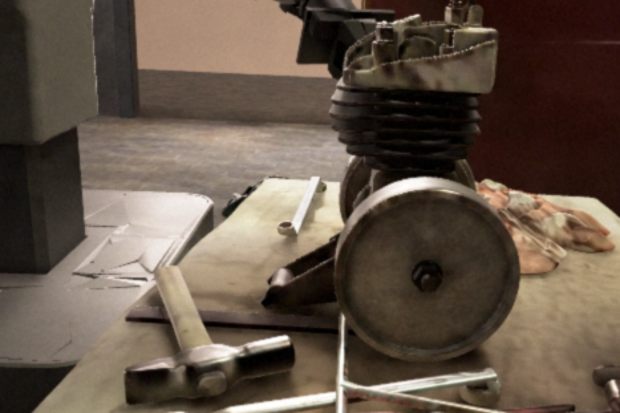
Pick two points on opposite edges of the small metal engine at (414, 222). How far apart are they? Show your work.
Physical span: about 23.6 cm
Opposite edges: (372, 346), (482, 26)
Apparent span = sqrt((482 - 372)^2 + (346 - 26)^2) = 338 px
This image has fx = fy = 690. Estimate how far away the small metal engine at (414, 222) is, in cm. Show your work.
Distance = focal length * physical span / apparent span = 690 * 23.6 / 338 = 48.2 cm
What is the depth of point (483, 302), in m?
0.480
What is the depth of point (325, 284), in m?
0.535
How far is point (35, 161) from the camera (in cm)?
71.7
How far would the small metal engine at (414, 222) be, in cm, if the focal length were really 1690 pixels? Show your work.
Distance = focal length * physical span / apparent span = 1690 * 23.6 / 338 = 118.0 cm
